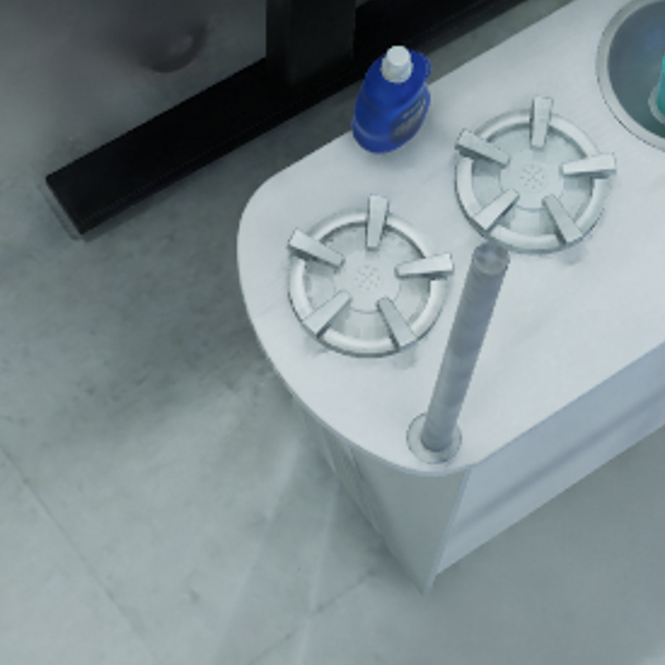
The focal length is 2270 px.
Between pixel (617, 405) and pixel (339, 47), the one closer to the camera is pixel (617, 405).
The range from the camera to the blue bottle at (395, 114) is 1.87m.
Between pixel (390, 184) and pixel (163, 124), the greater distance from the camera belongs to pixel (163, 124).
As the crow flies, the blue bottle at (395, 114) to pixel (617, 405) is 0.36m.
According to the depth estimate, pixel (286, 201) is 1.92m from the camera.
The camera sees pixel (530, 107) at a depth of 1.94m.
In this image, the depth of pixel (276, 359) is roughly 1.86m.
